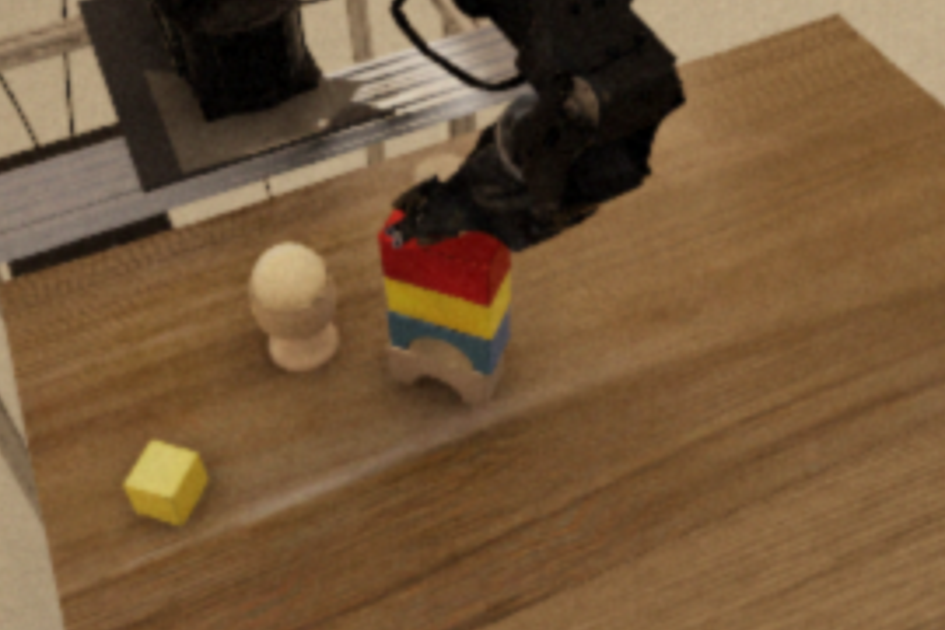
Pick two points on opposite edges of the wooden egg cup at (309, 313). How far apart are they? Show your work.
True size ≈ 4.3 cm
Endpoints: (262, 328), (335, 306)
Size in pixels = √((335 − 262)² + (328 − 306)²) = 76 px
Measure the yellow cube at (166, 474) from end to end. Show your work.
True size ≈ 3.8 cm
Endpoints: (154, 517), (175, 448)
Size in pixels = √((175 − 154)² + (517 − 448)²) = 72 px
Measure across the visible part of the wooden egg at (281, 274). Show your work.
True size ≈ 4.0 cm
Endpoints: (252, 274), (324, 274)
Size in pixels = 324 − 252 = 72 px
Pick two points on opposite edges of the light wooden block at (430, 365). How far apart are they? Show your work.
True size ≈ 6.4 cm
Endpoints: (388, 356), (496, 381)
Size in pixels = √((496 − 388)² + (381 − 356)²) = 111 px
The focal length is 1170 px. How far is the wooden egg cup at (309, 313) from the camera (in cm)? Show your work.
Distance from the camera = focal length × true size / size in pixels = 1170 × 4.3 / 76 = 66.2 cm
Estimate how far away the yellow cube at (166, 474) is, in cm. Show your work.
Distance from the camera = focal length × true size / size in pixels = 1170 × 3.8 / 72 = 61.8 cm
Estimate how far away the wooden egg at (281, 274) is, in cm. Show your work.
Distance from the camera = focal length × true size / size in pixels = 1170 × 4.0 / 72 = 65.0 cm
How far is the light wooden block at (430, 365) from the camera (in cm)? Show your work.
Distance from the camera = focal length × true size / size in pixels = 1170 × 6.4 / 111 = 67.5 cm
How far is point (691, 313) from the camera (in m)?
0.70
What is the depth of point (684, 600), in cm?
43.6
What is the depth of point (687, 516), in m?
0.60
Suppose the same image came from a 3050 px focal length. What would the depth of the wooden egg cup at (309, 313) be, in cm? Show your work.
Distance from the camera = focal length × true size / size in pixels = 3050 × 4.3 / 76 = 172.6 cm
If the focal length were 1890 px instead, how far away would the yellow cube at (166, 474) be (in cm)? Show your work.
Distance from the camera = focal length × true size / size in pixels = 1890 × 3.8 / 72 = 99.8 cm
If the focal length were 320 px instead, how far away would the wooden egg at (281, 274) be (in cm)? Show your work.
Distance from the camera = focal length × true size / size in pixels = 320 × 4.0 / 72 = 17.8 cm
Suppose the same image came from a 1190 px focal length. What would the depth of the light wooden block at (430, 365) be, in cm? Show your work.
Distance from the camera = focal length × true size / size in pixels = 1190 × 6.4 / 111 = 68.6 cm
